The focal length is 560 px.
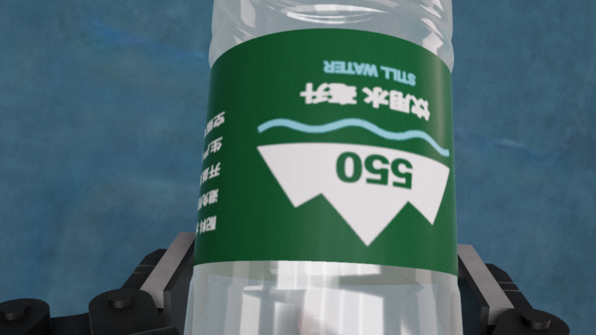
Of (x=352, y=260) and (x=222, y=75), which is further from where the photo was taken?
(x=222, y=75)

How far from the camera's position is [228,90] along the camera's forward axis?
0.128 m

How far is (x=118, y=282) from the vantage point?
0.292m

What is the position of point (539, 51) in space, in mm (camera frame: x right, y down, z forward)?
(155, -74, 363)

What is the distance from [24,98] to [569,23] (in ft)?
1.087

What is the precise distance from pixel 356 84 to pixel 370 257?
0.117 feet

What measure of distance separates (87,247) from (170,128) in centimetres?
7.4

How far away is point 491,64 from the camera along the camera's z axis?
0.353 m

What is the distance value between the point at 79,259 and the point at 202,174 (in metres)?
0.182

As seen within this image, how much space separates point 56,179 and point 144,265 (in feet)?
0.549

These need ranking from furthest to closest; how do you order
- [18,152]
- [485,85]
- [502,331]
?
[485,85] → [18,152] → [502,331]

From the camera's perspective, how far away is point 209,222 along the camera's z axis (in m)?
0.123

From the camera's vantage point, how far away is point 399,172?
11.5cm

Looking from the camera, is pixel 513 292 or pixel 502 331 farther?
pixel 513 292

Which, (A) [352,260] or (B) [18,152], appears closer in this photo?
(A) [352,260]

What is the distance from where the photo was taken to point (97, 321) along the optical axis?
0.103 metres

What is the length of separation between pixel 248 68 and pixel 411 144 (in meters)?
0.039

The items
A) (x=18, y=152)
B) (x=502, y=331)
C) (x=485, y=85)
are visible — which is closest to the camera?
(x=502, y=331)

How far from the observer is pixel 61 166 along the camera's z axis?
0.930ft

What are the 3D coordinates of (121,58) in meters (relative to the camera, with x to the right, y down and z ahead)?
(-0.091, -0.057, 0.291)

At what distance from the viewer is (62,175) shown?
0.931 feet

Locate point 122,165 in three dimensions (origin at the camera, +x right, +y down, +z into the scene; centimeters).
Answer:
(-9.1, -0.1, 29.2)

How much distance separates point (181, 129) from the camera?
30.0 centimetres
